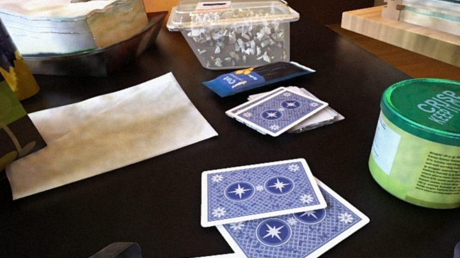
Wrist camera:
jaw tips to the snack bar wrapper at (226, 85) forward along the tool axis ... 271 mm.
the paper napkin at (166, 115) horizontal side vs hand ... Left.
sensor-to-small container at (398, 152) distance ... 200 mm.
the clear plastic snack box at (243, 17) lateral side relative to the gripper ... Left.
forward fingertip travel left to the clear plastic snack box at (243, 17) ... 325 mm.
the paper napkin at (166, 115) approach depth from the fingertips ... 227 mm.
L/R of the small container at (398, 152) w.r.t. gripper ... Right.
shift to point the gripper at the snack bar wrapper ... Left: 64 mm and up: 104 mm.
